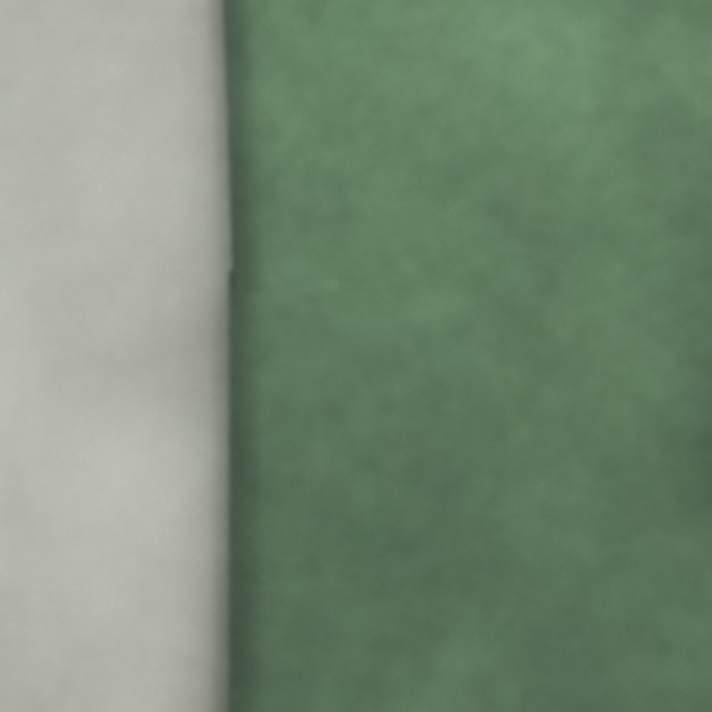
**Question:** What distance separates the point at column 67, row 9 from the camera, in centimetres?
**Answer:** Approximately 28.6 centimetres.

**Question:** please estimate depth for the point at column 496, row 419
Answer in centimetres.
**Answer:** Its depth is about 22.6 centimetres.

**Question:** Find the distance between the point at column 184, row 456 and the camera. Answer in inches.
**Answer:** Roughly 9.3 inches from the viewpoint.

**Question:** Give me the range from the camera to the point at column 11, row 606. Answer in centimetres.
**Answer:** It's 22.9 centimetres away.

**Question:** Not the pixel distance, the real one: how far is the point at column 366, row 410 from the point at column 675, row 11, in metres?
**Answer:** Looks like 0.082 metres.

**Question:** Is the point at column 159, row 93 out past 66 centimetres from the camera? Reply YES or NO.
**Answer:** NO.

